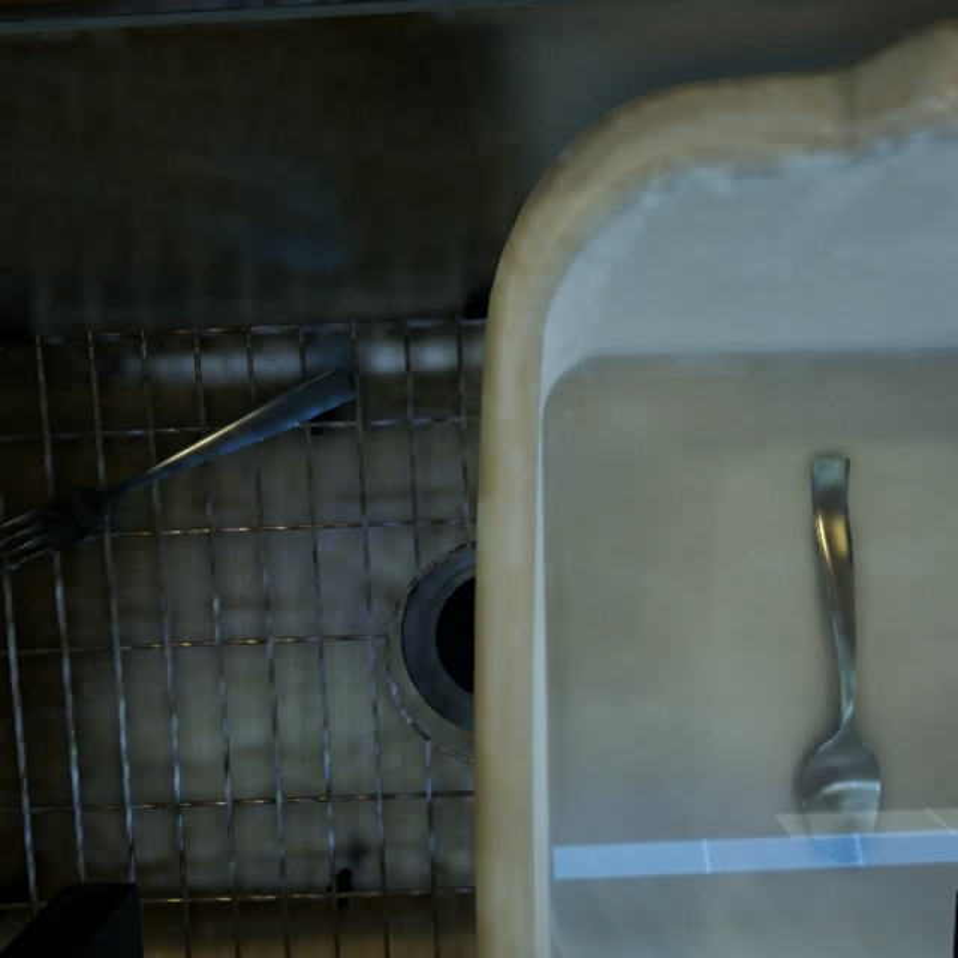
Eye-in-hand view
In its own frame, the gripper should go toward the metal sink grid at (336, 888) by 8.3 cm left and 18.1 cm down.
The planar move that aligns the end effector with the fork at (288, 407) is 10.3 cm left and 7.2 cm up.
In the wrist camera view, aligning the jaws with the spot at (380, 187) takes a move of 3.8 cm left and 13.5 cm up.
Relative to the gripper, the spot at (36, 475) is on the left.
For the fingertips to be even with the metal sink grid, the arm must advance 24.4 cm.
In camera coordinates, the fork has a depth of 31.6 cm.
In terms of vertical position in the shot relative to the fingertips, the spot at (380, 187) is further up.
